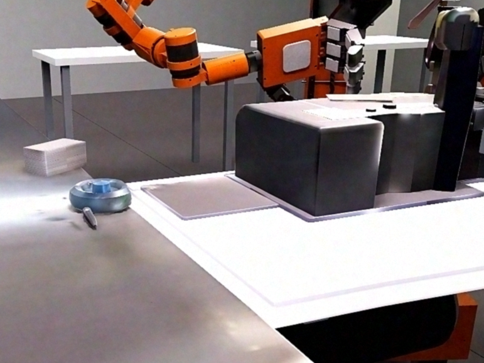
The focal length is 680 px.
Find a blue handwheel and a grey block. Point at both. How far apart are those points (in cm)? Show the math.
Blue handwheel: pixel (114, 194), depth ≈ 116.7 cm
Grey block: pixel (53, 159), depth ≈ 140.6 cm
Difference across the image ≈ 17.2 cm
Depth difference = 140.6 - 116.7 = 23.9 cm
Distance = √(difference across the image² + depth difference²) = √(17.2² + 23.9²) = 29.4 cm
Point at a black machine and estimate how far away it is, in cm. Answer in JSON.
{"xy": [432, 159], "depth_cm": 113.3}
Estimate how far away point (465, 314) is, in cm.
169.6
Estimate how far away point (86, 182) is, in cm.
123.3
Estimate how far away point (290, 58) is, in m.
1.43
